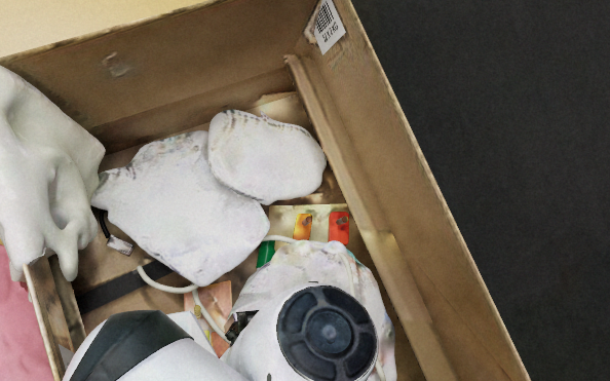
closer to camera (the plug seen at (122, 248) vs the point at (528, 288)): the plug seen at (122, 248)
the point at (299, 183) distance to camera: 92.2 cm
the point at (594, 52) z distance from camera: 200.0 cm
